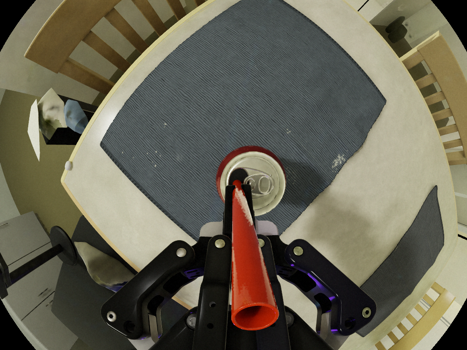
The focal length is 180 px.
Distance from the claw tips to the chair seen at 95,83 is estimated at 16.0 inches.
